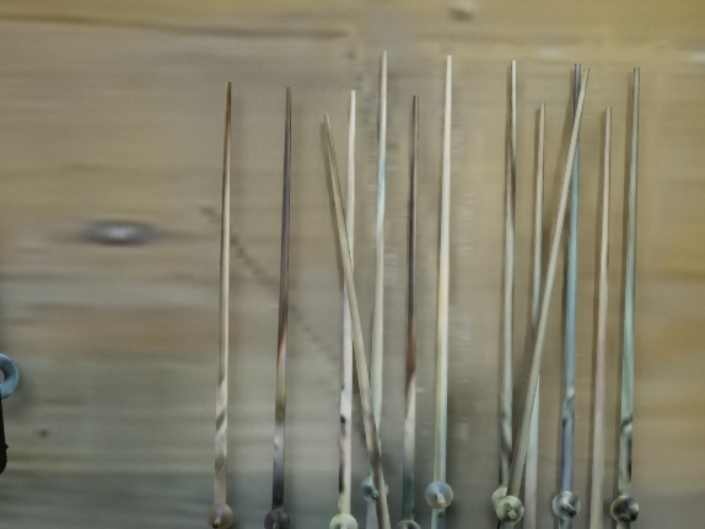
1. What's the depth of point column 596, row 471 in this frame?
131 millimetres.
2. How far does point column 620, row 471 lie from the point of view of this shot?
131 millimetres.
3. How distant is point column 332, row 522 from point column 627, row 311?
79 millimetres.
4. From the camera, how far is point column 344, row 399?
131 millimetres.
